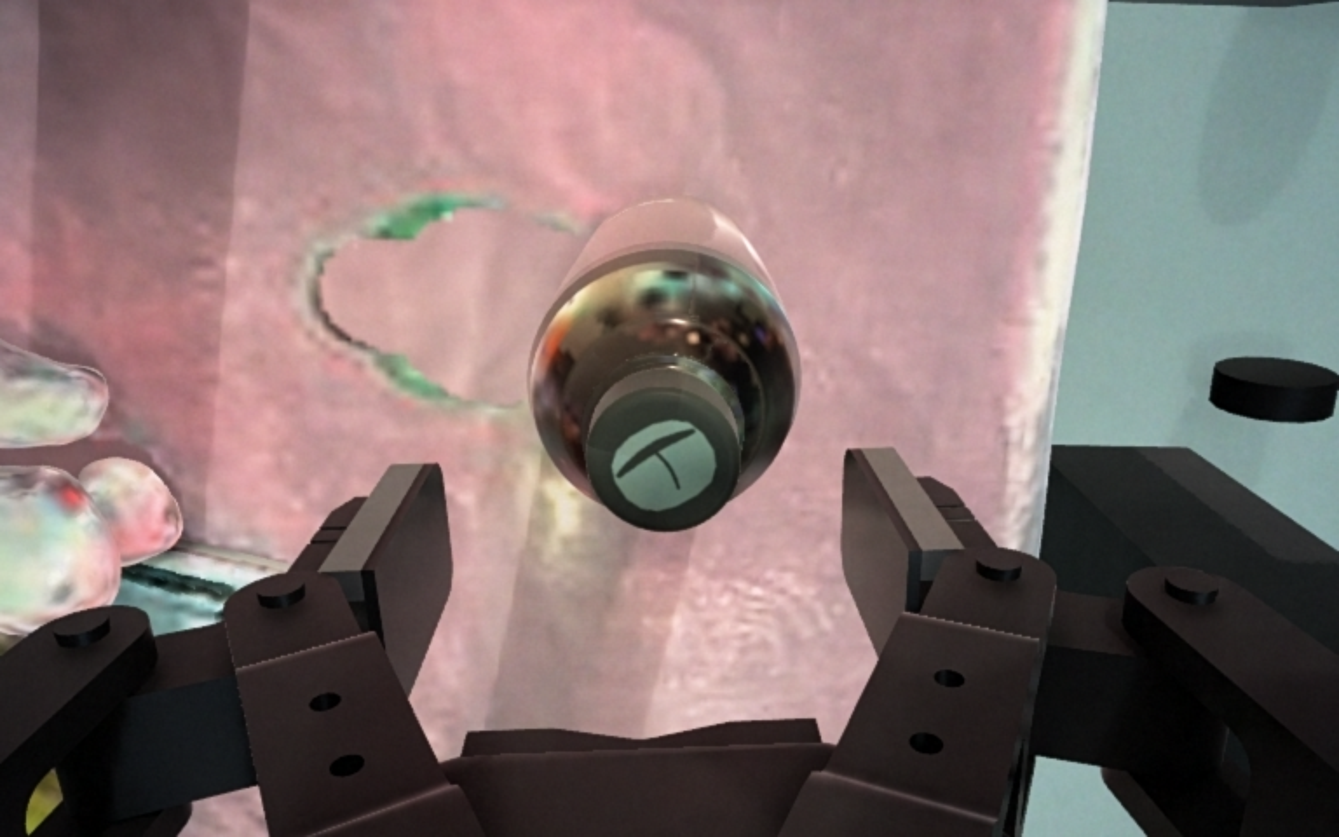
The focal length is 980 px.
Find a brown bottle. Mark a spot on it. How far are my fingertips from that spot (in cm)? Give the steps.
Where the fingertips would meet: pixel (645, 516), depth ~ 15.1 cm
Brown bottle: pixel (708, 316), depth ~ 20.0 cm
Forward = object depth - fingertip depth = 20.0 - 15.1 = 4.9 cm
Right of the fingertips ~ 1.2 cm
Down from the fingertips ~ -3.6 cm
Straight-line distance = sqrt(forward**2 + right**2 + down**2) = sqrt(4.9**2 + 1.2**2 + (-3.6)**2) = 6.2 cm
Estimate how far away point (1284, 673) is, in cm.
8.8
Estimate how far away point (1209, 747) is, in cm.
10.2
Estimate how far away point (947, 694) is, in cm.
7.8
